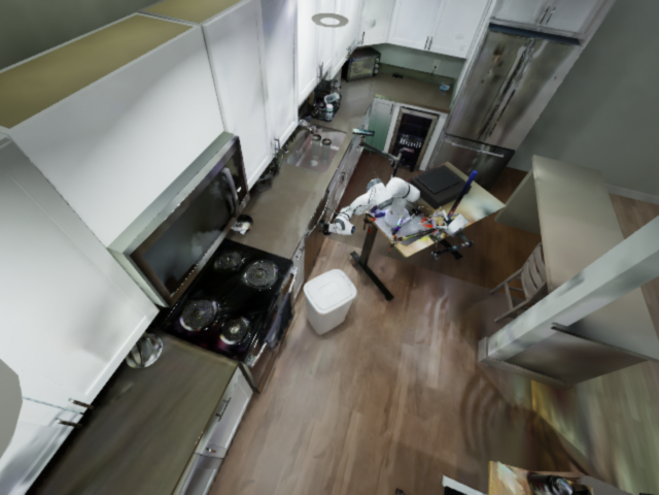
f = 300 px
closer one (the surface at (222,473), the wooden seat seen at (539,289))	The surface at (222,473).
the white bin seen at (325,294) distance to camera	7.9 feet.
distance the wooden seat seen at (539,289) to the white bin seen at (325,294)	5.7 feet.
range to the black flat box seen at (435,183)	9.1 feet.
